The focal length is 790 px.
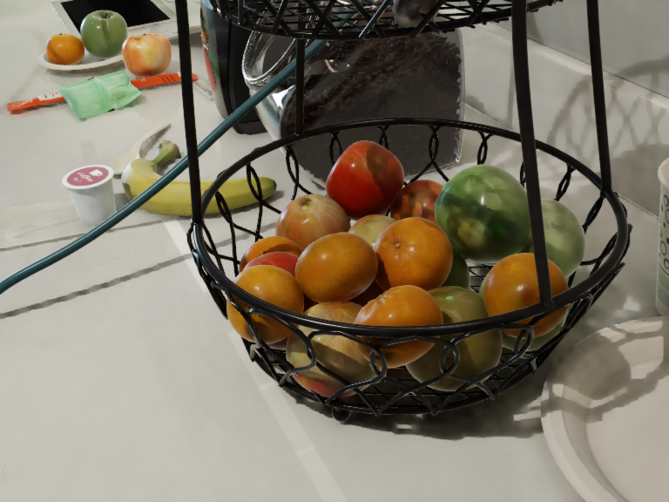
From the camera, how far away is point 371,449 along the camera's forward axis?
514 mm

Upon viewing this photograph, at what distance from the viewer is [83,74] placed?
3.818ft

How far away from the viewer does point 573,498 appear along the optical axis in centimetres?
47.1

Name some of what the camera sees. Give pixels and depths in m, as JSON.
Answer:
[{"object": "green packet", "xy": [117, 89], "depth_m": 1.053}, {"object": "green apple", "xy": [104, 30], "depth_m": 1.164}, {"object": "orange", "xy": [354, 261], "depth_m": 0.501}]

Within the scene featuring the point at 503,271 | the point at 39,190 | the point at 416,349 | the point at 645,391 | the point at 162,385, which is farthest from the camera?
the point at 39,190

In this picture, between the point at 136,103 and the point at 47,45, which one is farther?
the point at 47,45

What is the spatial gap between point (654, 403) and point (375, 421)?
0.189 metres

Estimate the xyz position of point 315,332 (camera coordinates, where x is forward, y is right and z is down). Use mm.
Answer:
(459, -11, 48)

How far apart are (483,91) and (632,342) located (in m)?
0.447

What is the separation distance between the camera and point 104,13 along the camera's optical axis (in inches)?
46.86

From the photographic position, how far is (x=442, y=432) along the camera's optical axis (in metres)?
0.522

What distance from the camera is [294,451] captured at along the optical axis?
1.695 feet

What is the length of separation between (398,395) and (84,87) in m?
0.749

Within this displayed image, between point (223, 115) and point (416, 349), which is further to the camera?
point (223, 115)

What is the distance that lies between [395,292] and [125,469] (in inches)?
8.45

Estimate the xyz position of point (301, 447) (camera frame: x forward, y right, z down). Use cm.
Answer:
(52.0, -2.2, 13.0)

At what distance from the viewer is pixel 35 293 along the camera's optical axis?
0.692 metres

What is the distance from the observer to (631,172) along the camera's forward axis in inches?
29.13
